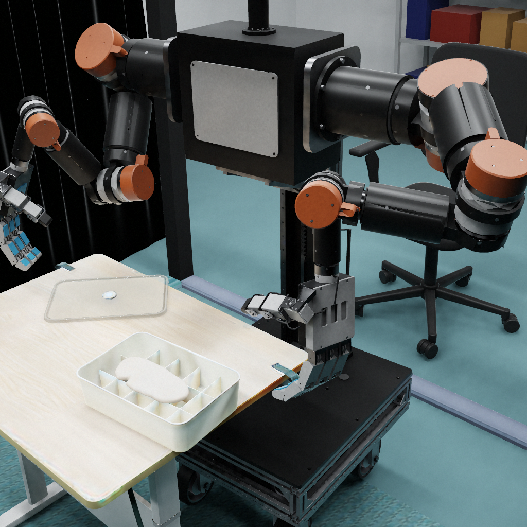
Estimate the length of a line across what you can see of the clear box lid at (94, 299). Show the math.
Physical size ≈ 30.3 cm
Endpoints: (48, 302), (167, 295)
Size in the image = √((167 − 48)² + (302 − 295)²) = 119 px
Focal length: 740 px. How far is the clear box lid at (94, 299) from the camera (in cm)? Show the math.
Depth = focal length × physical size ÷ size in the image = 740 × 30.3 ÷ 119 = 188.4 cm
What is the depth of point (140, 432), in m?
1.444
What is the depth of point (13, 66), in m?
2.753
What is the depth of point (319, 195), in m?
1.109
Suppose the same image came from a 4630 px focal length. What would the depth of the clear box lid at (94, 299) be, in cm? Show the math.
Depth = focal length × physical size ÷ size in the image = 4630 × 30.3 ÷ 119 = 1178.9 cm
